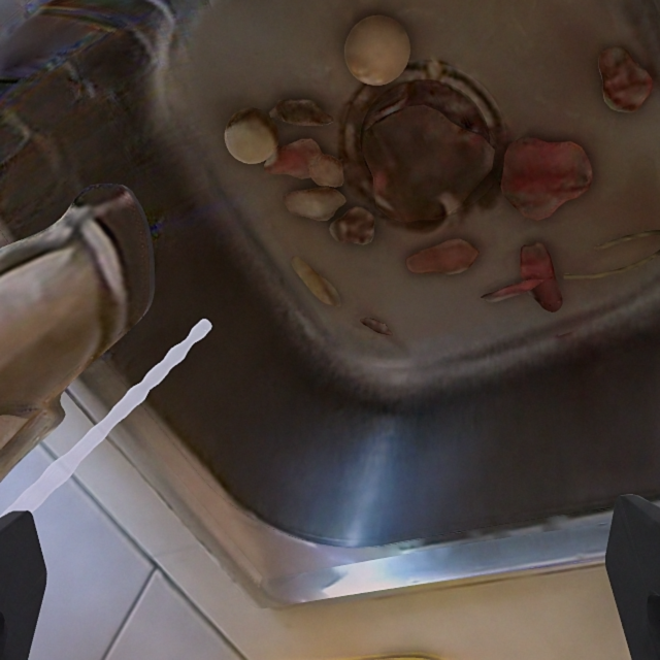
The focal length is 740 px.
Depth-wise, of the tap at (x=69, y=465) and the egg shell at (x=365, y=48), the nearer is the tap.
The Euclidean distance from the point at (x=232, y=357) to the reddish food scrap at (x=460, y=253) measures 182 mm.
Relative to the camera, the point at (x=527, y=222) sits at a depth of 521 mm.
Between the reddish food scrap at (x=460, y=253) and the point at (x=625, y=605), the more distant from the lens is the reddish food scrap at (x=460, y=253).
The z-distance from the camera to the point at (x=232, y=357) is 528 mm.
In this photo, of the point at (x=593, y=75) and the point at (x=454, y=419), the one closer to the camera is the point at (x=593, y=75).
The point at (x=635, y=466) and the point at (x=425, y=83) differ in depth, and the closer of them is the point at (x=635, y=466).
